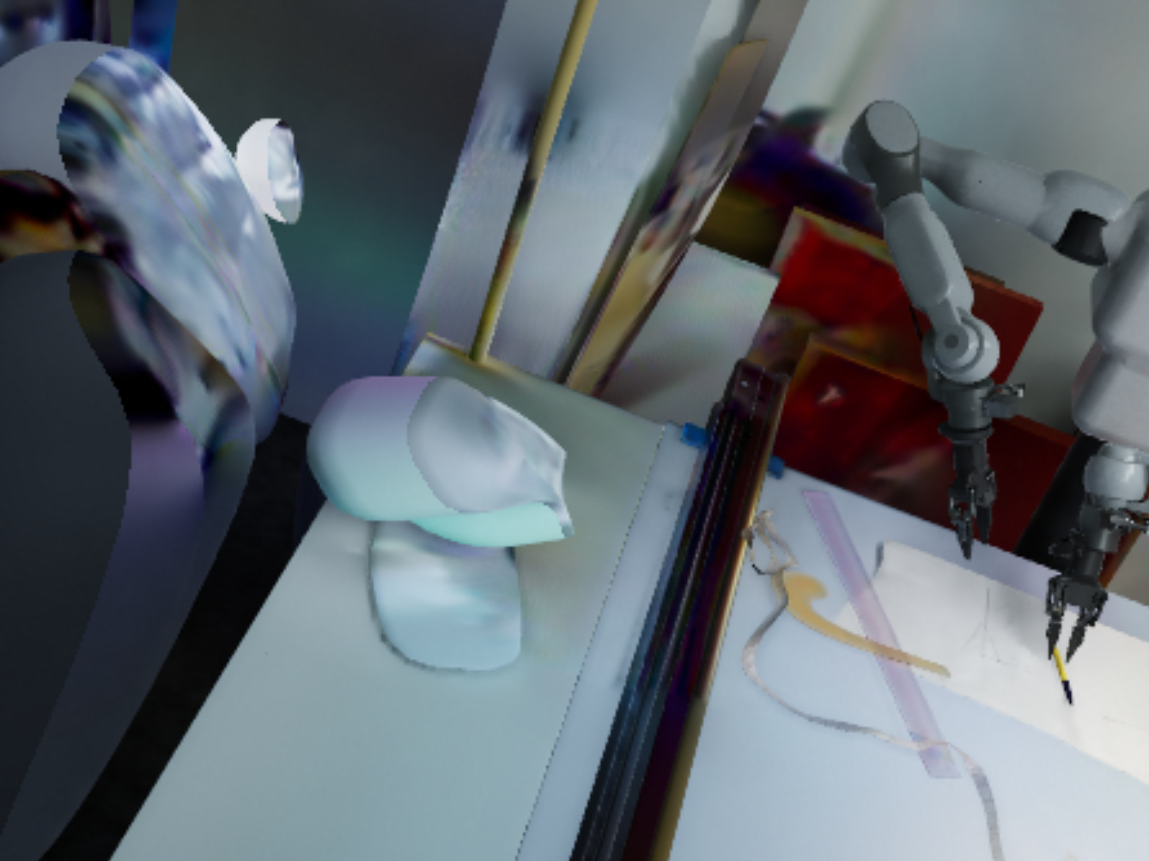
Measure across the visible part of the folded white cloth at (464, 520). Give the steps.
Physical size: about 39.4 cm
Edges: (400, 376), (520, 643)
Size in pixels = sqrt((520 - 400)^2 + (643 - 376)^2) = 293 px
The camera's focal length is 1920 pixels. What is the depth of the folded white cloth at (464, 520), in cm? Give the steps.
Distance = focal length * physical size / size in pixels = 1920 * 39.4 / 293 = 258.2 cm
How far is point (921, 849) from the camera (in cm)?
250.2
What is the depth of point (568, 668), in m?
2.55
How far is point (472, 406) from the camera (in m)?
2.62
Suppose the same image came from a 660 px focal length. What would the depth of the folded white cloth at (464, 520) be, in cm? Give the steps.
Distance = focal length * physical size / size in pixels = 660 * 39.4 / 293 = 88.8 cm
